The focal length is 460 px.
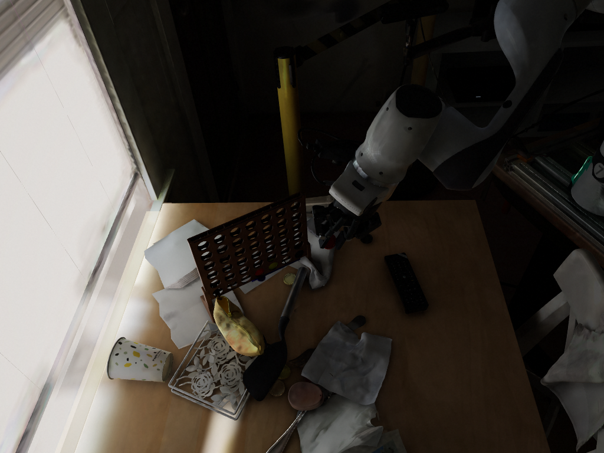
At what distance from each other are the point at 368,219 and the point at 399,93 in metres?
0.274

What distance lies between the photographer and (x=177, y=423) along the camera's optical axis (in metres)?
0.910

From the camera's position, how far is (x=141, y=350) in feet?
3.104

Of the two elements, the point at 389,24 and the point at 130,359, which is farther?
the point at 389,24

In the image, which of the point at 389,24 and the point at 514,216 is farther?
the point at 389,24

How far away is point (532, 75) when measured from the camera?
685 mm

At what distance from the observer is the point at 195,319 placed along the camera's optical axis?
1.068 metres

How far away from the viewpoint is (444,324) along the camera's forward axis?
1024mm

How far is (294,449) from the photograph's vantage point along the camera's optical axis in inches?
34.07

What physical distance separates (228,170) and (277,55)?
1227 mm

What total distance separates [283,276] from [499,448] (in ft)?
1.889

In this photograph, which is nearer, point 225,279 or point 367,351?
point 367,351

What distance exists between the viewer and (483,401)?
90.4 centimetres

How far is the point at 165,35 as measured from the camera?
147.7cm

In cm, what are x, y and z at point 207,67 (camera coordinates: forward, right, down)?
(210.4, -42.7, -72.2)

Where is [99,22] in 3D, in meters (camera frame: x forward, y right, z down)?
(1.057, -0.462, -0.465)

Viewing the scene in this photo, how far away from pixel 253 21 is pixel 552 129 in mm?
1673
